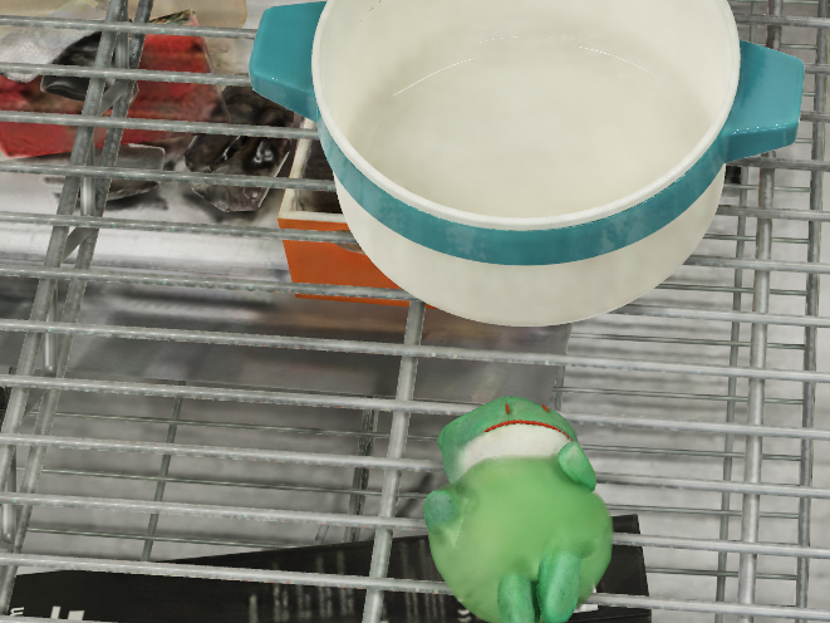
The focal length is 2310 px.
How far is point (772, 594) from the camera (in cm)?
147.3
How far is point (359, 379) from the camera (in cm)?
136.3
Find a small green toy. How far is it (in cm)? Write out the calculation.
Pixel: (548, 563)
Opposite edges: (430, 553), (596, 483)
Span in the image = sqrt((596 - 430)**2 + (553 - 483)**2) = 180 px
Real span ~ 4.9 cm
Distance from the camera = focal length * real span / span in the image = 2310 * 4.9 / 180 = 62.9 cm
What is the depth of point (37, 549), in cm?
149.2
